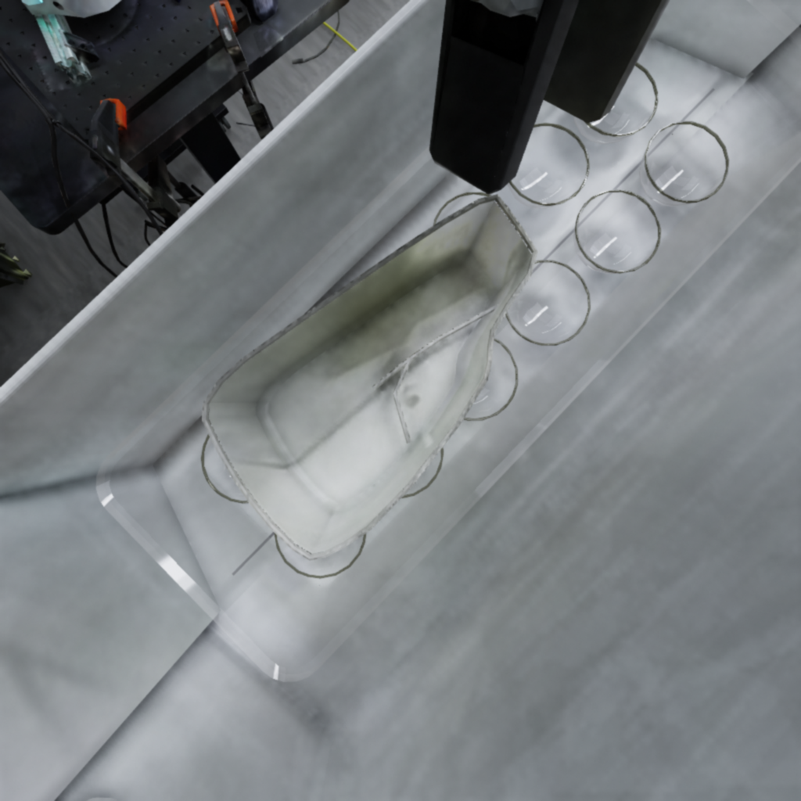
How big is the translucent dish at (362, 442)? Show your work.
Real size ≈ 13.2 cm
Edges: (240, 490), (519, 293)
Apparent size = sqrt((519 - 240)^2 + (490 - 293)^2) = 342 px
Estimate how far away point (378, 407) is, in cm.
13.5
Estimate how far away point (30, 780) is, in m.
0.074
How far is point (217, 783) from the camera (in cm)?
10.5
